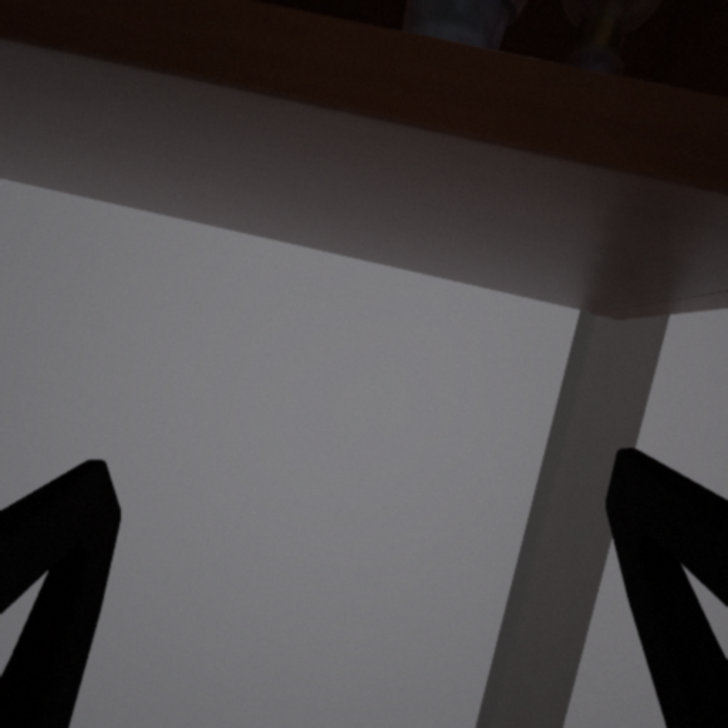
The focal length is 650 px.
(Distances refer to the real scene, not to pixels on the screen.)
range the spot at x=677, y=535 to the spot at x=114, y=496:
9.3 centimeters
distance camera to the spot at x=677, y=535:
9.3 centimeters
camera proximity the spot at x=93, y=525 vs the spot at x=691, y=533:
the spot at x=691, y=533
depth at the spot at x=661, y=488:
9.7 centimeters
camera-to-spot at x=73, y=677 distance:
10.2 centimeters
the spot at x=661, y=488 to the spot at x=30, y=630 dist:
9.8 centimeters
